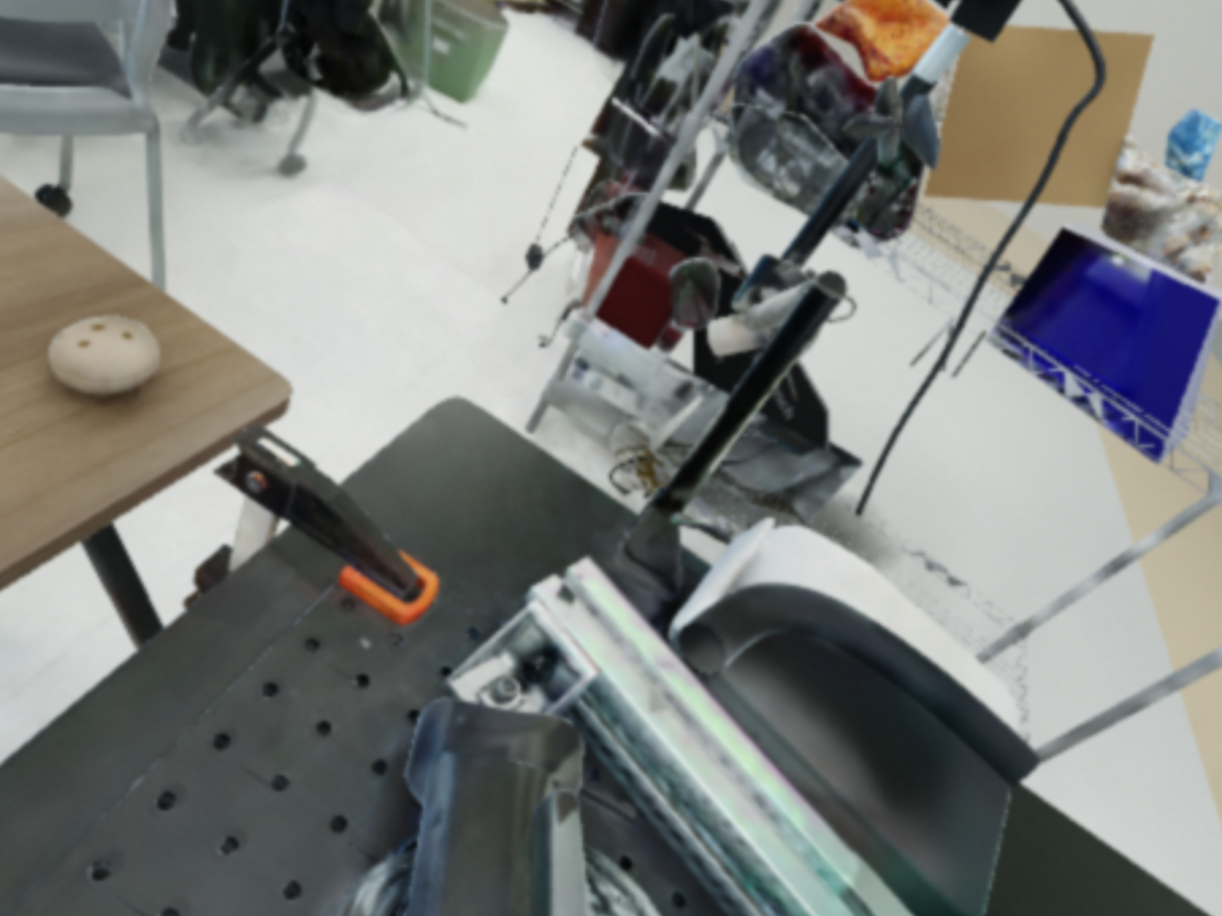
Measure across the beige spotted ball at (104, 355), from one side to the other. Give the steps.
Real size ≈ 4.4 cm
Edges: (104, 317), (104, 392)
Size in the image = 392 - 317 = 75 px
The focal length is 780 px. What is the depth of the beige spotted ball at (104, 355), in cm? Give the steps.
Distance = focal length · real size / size in the image = 780 · 4.4 / 75 = 45.8 cm
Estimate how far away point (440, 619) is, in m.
0.345
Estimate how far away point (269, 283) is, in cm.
172.4
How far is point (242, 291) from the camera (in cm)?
166.8
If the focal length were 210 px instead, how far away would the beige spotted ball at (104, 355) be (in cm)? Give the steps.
Distance = focal length · real size / size in the image = 210 · 4.4 / 75 = 12.3 cm
